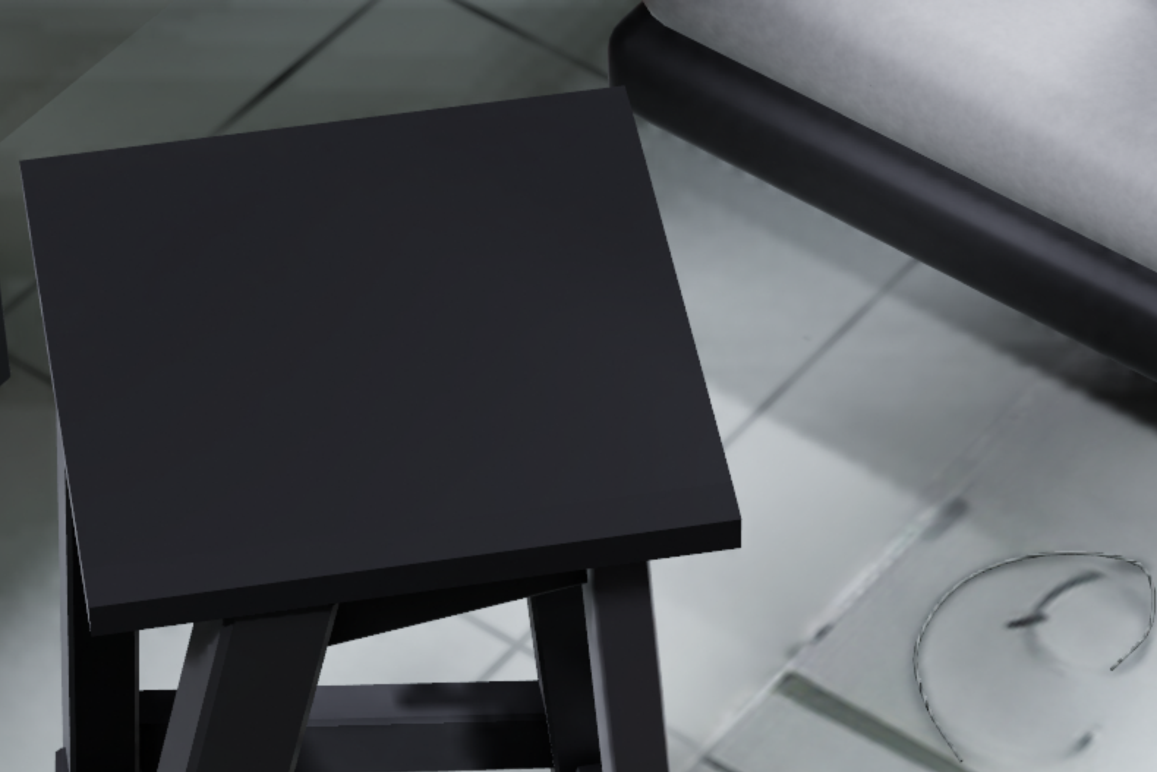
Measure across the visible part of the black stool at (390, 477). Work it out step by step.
Real size ≈ 28.4 cm
Opposite edges: (58, 494), (726, 460)
Apparent size = √((726 − 58)² + (494 − 460)²) = 669 px
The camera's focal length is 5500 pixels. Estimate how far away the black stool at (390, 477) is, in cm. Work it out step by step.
Distance = focal length × real size / apparent size = 5500 × 28.4 / 669 = 233.5 cm
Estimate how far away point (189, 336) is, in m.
2.397
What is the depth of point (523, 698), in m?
2.787
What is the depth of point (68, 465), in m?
2.342
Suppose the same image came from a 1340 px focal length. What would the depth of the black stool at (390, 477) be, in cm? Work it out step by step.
Distance = focal length × real size / apparent size = 1340 × 28.4 / 669 = 56.9 cm
